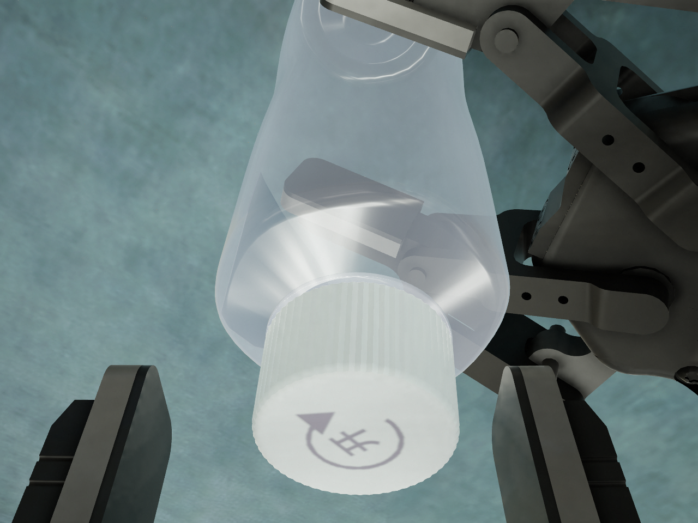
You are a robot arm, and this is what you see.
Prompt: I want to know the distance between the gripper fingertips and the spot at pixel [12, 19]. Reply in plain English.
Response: Around 20.4 centimeters to the spot at pixel [12, 19].

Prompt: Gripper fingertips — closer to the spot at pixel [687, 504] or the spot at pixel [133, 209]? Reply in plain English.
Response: It would be the spot at pixel [133, 209].

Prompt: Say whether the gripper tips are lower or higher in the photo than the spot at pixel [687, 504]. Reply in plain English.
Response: The gripper tips are higher in the photo.

